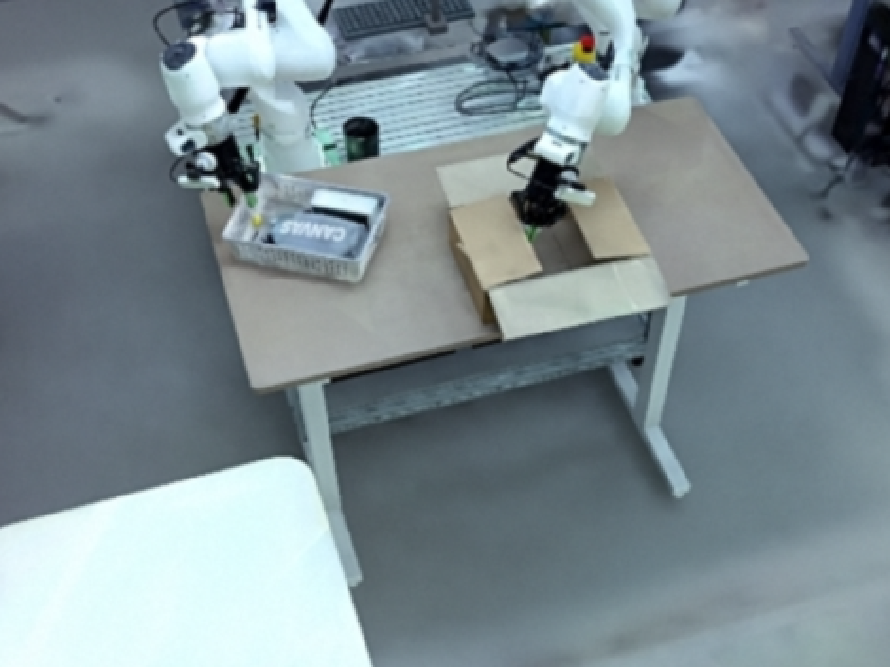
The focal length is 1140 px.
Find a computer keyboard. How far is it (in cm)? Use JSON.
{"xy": [351, 16], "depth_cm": 300.2}
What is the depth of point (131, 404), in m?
3.284
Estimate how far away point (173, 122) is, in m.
4.060
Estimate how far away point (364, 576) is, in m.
2.954
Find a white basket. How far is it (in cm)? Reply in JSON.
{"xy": [245, 243], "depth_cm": 229.9}
